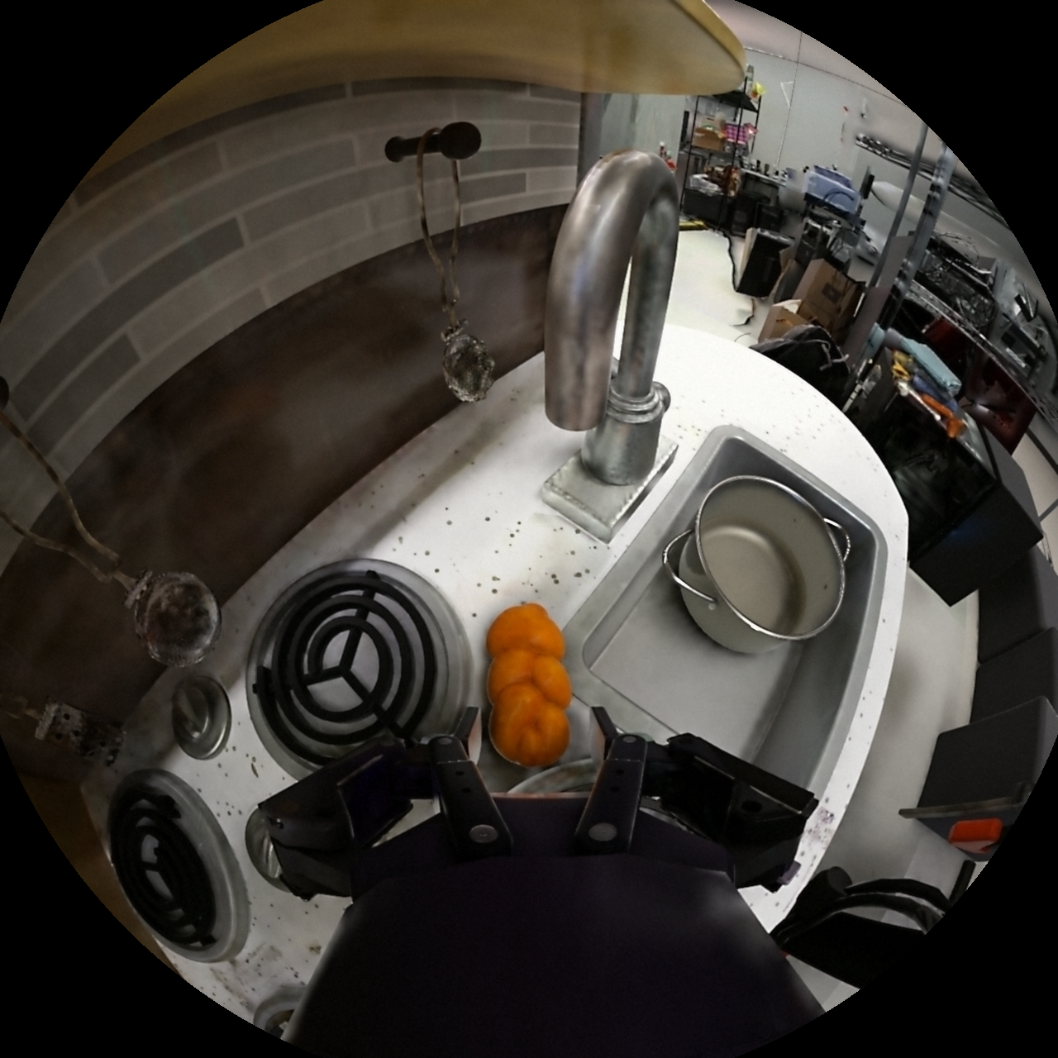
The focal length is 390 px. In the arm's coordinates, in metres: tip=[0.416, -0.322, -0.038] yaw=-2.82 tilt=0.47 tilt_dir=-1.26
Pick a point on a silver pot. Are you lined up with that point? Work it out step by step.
Silver pot: pixel (743, 568)
Going straight down, the gripper lands at: (534, 727)
Gap right in the picture ≈ 0.177 m
Gap up in the picture ≈ 0.118 m
Picture right, in the arm's axes = (cos(yaw), sin(yaw)) = (cos(-2.82), sin(-2.82)) = (-0.949, -0.316)
Picture up, in the arm's axes = (-sin(yaw), cos(yaw)) = (0.316, -0.949)
Move = gap right * picture right + gap up * picture up = 0.177 * (-0.949, -0.316) + 0.118 * (0.316, -0.949) = (-0.131, -0.168) m
New position = tip + move = (0.416, -0.322) + (-0.131, -0.168) = (0.285, -0.490) m
Distance to move = sqrt((-0.131)^2 + (-0.168)^2) = 0.213 m
Lined up (within 0.02 m)? 0.213 >= 0.02, so no
